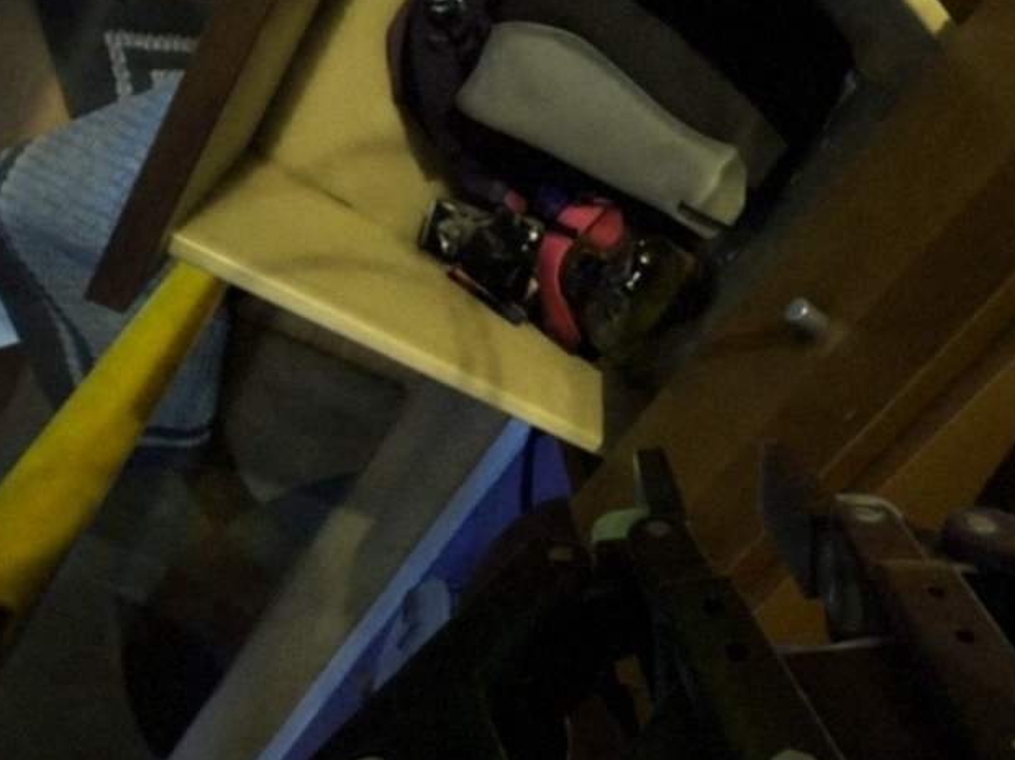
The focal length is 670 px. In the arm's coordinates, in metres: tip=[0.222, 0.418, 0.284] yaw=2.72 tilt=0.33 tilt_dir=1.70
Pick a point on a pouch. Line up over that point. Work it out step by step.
Pouch: pixel (663, 49)
Spot straight below the gripper: (529, 160)
Error right in the picture: about 0.080 m
Error up in the picture: about 0.063 m
Picture right, in the arm's axes = (cos(yaw), sin(yaw)) = (cos(2.72), sin(2.72)) = (-0.912, 0.409)
Picture up, in the arm's axes = (-sin(yaw), cos(yaw)) = (-0.409, -0.912)
Move = error right * picture right + error up * picture up = 0.080 * (-0.912, 0.409) + 0.063 * (-0.409, -0.912) = (-0.099, -0.025) m
New position = tip + move = (0.222, 0.418) + (-0.099, -0.025) = (0.123, 0.393) m
Length of the move = sqrt((-0.099)^2 + (-0.025)^2) = 0.102 m
Lined up before the move (within 0.02 m)? 0.102 >= 0.02, so no
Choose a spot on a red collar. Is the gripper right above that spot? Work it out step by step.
Red collar: pixel (605, 230)
Spot straight below the gripper: (529, 160)
Error right in the picture: about 0.044 m
Error up in the picture: about -0.043 m
Picture right, in the arm's axes = (cos(yaw), sin(yaw)) = (cos(2.72), sin(2.72)) = (-0.912, 0.409)
Picture up, in the arm's axes = (-sin(yaw), cos(yaw)) = (-0.409, -0.912)
Move = error right * picture right + error up * picture up = 0.044 * (-0.912, 0.409) + (-0.043) * (-0.409, -0.912) = (-0.023, 0.057) m
New position = tip + move = (0.222, 0.418) + (-0.023, 0.057) = (0.199, 0.475) m
Length of the move = sqrt((-0.023)^2 + 0.057^2) = 0.061 m
Lined up (within 0.02 m)? 0.061 >= 0.02, so no
